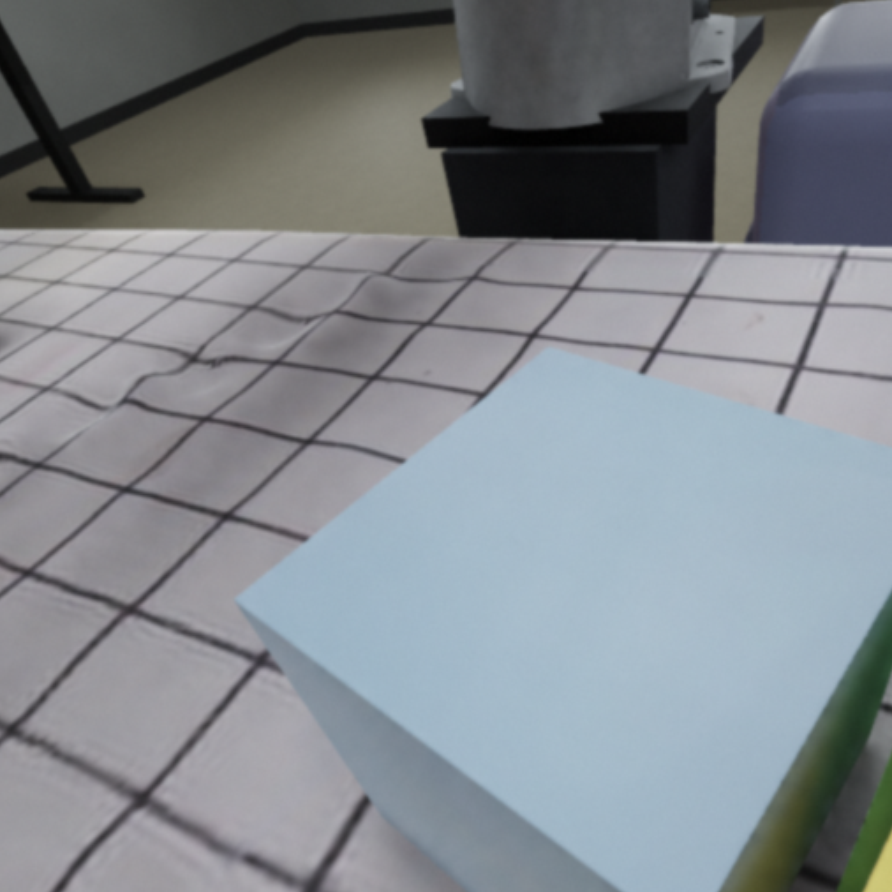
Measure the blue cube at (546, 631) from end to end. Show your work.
Actual span ≈ 8.6 cm
Endpoints: (333, 520), (844, 786)
Apparent span = √((844 - 333)² + (786 - 520)²) = 576 px
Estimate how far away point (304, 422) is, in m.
0.259
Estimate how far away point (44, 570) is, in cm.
22.1
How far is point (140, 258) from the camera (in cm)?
40.0
